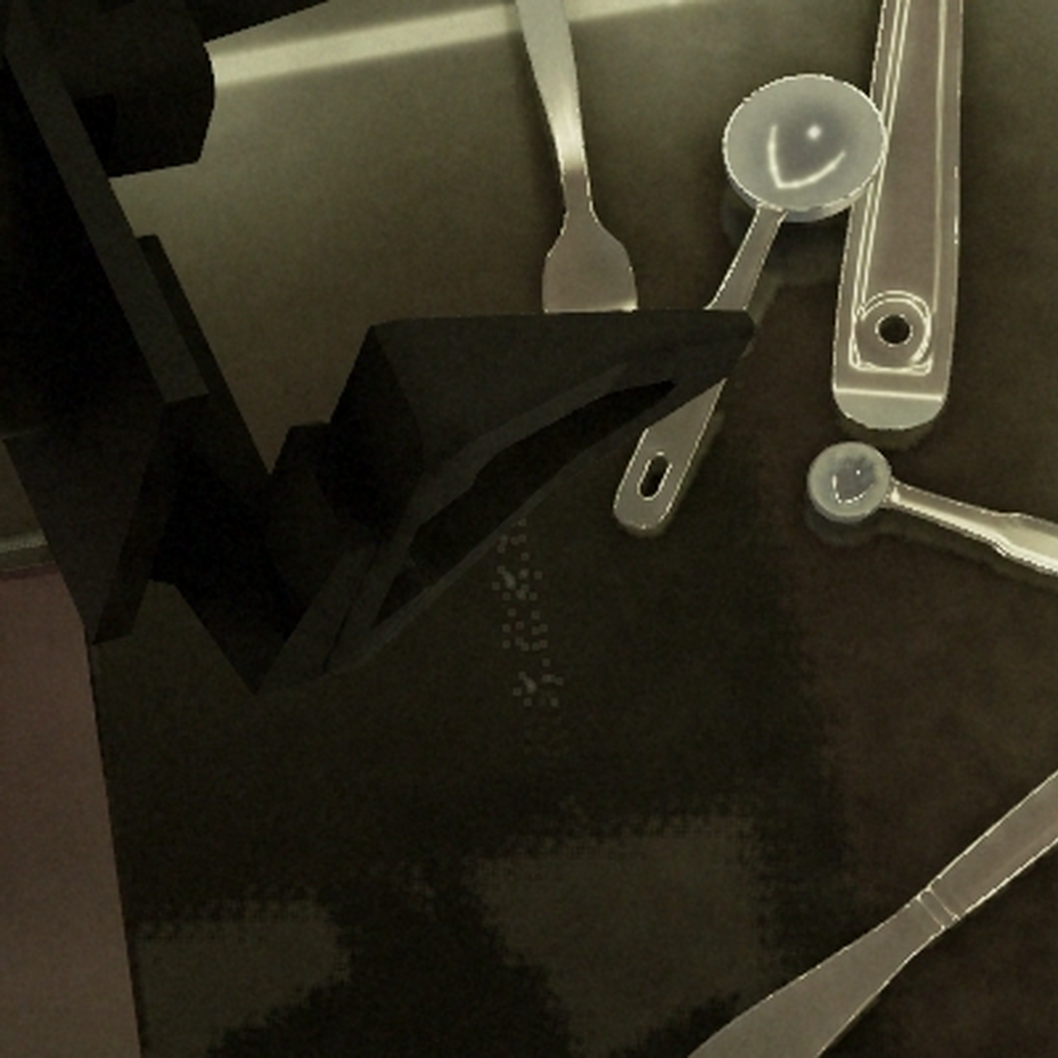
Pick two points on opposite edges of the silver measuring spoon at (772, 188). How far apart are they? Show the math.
Physical size ≈ 3.2 cm
Opposite edges: (722, 137), (804, 222)
Apparent size = √((804 − 722)² + (222 − 137)²) = 118 px
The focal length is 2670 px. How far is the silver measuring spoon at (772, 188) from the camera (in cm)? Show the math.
Depth = focal length × physical size / apparent size = 2670 × 3.2 / 118 = 72.4 cm
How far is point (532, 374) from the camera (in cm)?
36.4
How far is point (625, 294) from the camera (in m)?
0.69
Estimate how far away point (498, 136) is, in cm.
70.9
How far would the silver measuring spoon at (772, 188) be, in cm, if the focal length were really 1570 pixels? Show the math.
Depth = focal length × physical size / apparent size = 1570 × 3.2 / 118 = 42.6 cm
